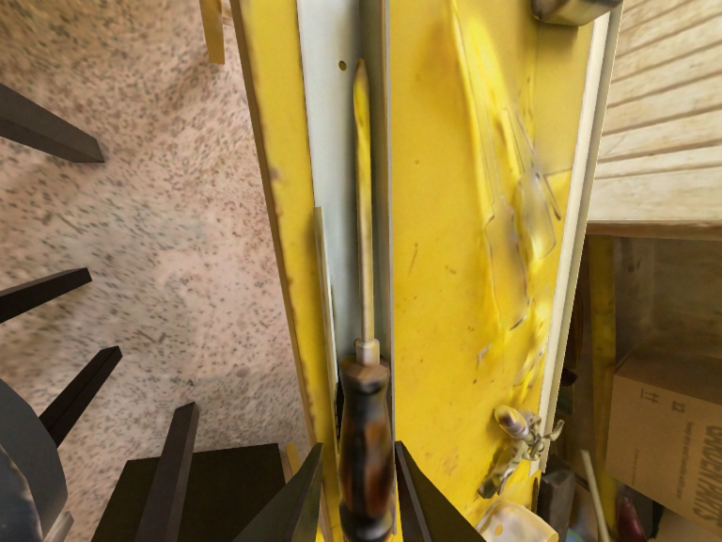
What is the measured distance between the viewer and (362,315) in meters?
0.13

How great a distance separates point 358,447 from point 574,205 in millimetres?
335

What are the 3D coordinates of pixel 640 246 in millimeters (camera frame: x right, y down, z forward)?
(988, -88, 809)

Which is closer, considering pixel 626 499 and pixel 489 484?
pixel 489 484

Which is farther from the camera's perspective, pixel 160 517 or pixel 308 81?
pixel 160 517

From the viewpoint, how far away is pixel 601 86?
0.24m

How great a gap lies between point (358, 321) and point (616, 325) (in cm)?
101.4

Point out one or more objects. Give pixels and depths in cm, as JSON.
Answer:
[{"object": "long pale metal strip", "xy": [553, 373], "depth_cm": 33.1}, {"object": "metal fitting", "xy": [528, 423], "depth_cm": 27.2}, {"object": "dark-handled screwdriver", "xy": [363, 471], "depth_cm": 13.4}]

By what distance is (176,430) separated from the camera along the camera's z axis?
523 millimetres

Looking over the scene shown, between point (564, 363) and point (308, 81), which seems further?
point (564, 363)

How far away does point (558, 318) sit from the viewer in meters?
0.30

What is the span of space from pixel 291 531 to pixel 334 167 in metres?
0.16

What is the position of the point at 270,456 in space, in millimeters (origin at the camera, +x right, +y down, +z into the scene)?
(-273, 559, 690)

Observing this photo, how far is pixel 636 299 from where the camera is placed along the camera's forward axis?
81.4 cm

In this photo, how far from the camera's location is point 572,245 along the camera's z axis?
28.2 cm

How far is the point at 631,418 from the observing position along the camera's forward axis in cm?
69.0

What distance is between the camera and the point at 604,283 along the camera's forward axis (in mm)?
726

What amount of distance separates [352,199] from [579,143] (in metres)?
0.28
